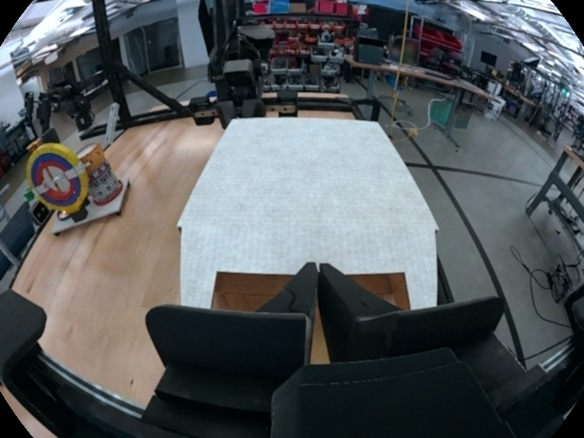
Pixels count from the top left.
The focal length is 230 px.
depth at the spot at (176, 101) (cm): 57.1
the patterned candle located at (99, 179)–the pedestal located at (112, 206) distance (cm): 5.2
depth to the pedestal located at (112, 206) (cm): 32.1
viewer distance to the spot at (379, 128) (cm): 27.6
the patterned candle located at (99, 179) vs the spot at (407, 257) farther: patterned candle located at (99, 179)
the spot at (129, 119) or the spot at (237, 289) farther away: spot at (129, 119)
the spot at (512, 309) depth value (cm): 92.8
